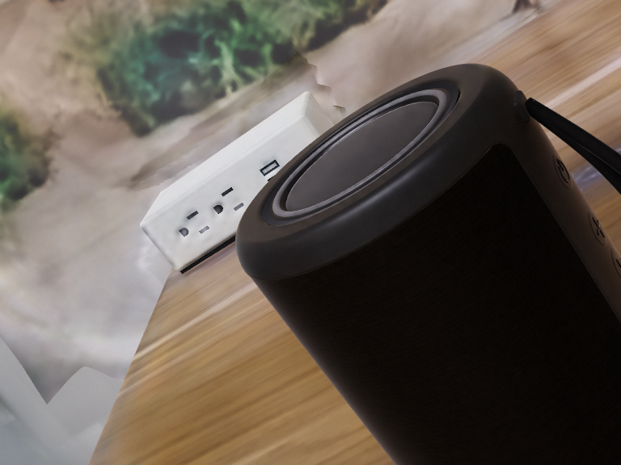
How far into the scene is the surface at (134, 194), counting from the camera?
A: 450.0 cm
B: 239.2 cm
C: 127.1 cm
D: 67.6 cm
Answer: D: 67.6 cm
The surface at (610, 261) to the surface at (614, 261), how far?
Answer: 0.2 cm
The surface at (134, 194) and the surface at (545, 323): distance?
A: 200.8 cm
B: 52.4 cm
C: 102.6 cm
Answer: B: 52.4 cm
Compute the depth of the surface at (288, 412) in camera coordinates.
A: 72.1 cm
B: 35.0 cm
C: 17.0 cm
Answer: B: 35.0 cm
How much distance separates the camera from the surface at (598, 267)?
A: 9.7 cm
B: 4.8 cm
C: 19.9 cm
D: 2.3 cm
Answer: C: 19.9 cm
